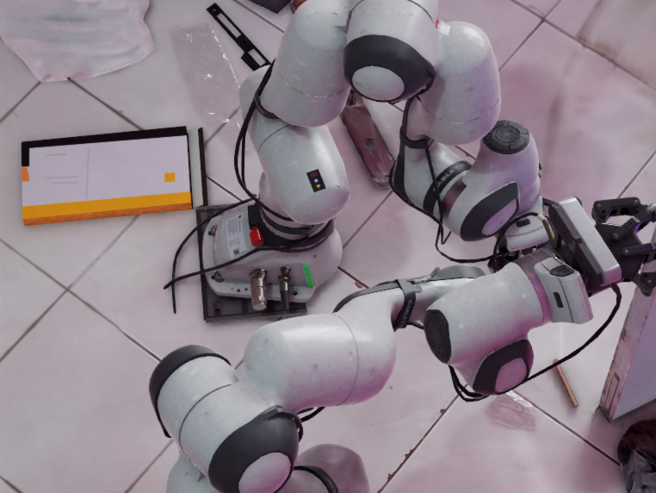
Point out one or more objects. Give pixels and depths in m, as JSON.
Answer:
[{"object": "black strike plate", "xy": [251, 63], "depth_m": 3.151}, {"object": "clear plastic wrapper", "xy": [499, 407], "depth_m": 2.852}, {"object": "clear plastic sleeve", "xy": [214, 83], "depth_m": 3.126}]

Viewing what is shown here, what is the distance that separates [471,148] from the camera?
3074 millimetres

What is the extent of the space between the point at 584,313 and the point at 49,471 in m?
0.989

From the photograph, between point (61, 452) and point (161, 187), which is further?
point (161, 187)

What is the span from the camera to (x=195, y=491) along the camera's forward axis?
2.138 meters

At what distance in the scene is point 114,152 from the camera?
3.045 metres

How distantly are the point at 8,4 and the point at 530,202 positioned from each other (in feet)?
3.351

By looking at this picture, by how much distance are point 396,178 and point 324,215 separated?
0.541ft

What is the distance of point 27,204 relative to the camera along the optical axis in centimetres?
300.0

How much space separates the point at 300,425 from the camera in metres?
2.097

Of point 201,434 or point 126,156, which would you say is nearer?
point 201,434

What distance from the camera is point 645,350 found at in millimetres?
2627

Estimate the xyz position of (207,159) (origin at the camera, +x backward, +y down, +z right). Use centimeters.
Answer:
(-306.6, -14.5, -20.3)

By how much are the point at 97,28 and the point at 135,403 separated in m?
0.683

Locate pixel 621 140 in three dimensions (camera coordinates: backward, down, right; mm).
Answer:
(-3080, -179, 493)

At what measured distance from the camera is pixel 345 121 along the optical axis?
3.088 metres

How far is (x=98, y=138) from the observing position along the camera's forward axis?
10.033ft

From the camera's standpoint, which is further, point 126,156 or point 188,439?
point 126,156
